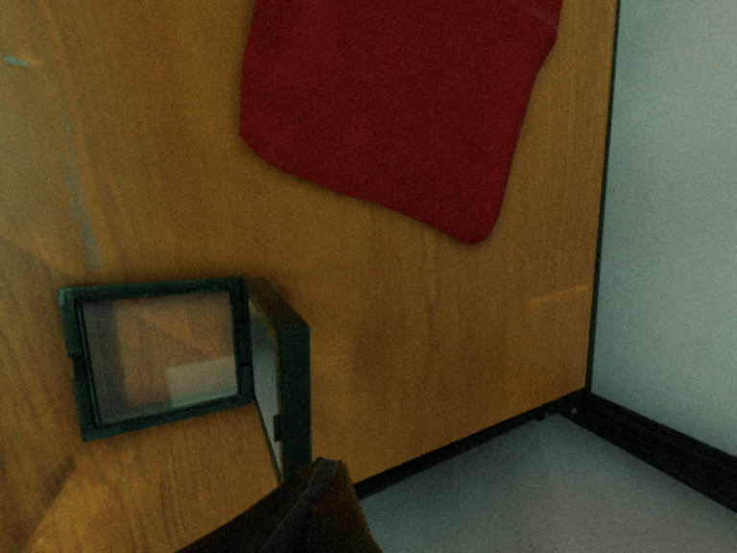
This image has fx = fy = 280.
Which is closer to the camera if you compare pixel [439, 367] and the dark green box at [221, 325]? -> the dark green box at [221, 325]
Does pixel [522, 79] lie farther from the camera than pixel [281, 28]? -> yep
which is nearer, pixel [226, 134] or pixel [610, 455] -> pixel [226, 134]
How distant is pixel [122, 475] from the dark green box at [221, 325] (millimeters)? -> about 88 millimetres
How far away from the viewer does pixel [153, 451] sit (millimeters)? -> about 144 millimetres
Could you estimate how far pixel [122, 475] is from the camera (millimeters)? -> about 140 millimetres
